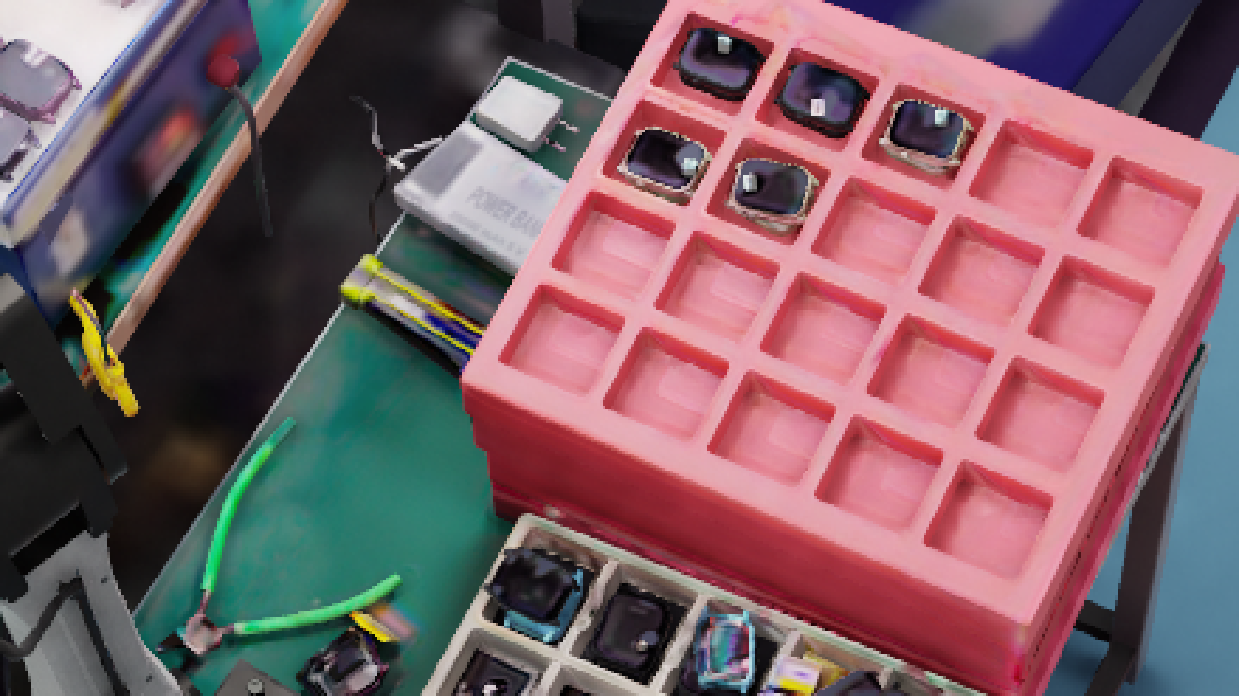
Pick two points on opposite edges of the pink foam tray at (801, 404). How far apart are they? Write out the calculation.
Physical size ≈ 36.5 cm
Opposite edges: (577, 165), (1142, 410)
Size in pixels = √((1142 - 577)² + (410 - 165)²) = 616 px
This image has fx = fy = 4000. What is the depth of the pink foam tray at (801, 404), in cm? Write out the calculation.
Depth = focal length × physical size / size in pixels = 4000 × 36.5 / 616 = 237.0 cm
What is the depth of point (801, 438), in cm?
232.4
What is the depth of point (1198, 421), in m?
3.013
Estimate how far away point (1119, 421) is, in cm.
229.1
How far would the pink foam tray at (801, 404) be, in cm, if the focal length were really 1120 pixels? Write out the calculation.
Depth = focal length × physical size / size in pixels = 1120 × 36.5 / 616 = 66.4 cm
